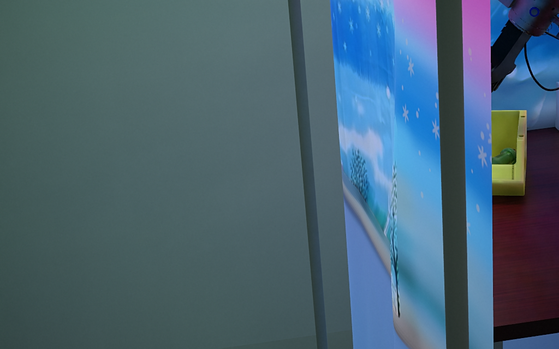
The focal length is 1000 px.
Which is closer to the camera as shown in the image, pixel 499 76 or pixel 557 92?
pixel 499 76

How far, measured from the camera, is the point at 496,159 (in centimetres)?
146.5

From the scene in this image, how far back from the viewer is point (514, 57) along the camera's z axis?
55.49 inches

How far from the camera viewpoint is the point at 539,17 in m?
1.33

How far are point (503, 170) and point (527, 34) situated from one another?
0.622ft

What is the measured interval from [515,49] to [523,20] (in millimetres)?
55

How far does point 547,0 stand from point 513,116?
0.24 m

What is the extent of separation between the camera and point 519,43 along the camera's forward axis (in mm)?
1381

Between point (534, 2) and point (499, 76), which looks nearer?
point (534, 2)

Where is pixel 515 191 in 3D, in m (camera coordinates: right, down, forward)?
(0.331, 0.024, 1.399)

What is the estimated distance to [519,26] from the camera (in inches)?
53.07

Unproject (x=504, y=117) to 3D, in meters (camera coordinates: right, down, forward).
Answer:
(0.343, -0.087, 1.521)

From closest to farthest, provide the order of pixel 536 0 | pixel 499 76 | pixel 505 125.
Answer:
pixel 536 0 → pixel 499 76 → pixel 505 125

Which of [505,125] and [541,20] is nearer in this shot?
[541,20]

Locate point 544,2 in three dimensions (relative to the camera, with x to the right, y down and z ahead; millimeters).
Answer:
(351, -228, 1320)

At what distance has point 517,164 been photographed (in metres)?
1.38

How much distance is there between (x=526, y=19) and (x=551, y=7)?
0.116ft

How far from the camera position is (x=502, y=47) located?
4.527 feet

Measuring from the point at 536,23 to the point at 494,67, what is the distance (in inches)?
3.41

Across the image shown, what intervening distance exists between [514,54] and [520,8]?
0.08 meters

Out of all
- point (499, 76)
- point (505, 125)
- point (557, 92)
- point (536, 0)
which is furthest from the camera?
point (557, 92)

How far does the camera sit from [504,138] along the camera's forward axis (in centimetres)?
153.4

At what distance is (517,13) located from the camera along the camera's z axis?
1.35 meters
